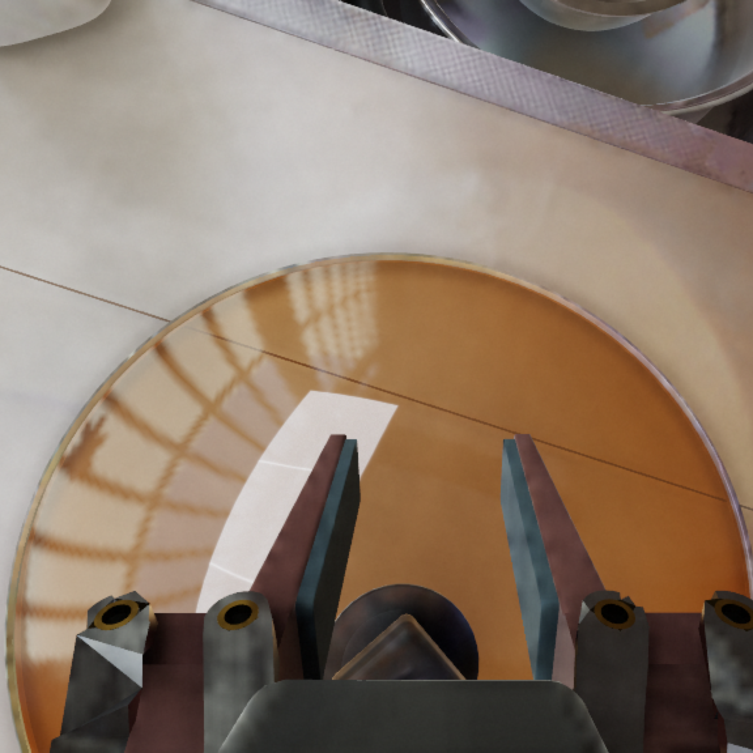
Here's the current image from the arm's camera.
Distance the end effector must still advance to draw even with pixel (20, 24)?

140 mm

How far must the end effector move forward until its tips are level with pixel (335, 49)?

165 mm

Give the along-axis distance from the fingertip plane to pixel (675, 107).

266 mm

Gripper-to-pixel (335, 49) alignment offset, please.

left: 45 mm, up: 123 mm

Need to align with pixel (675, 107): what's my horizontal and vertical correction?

right: 154 mm, up: 104 mm

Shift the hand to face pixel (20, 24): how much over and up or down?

left: 171 mm, up: 128 mm

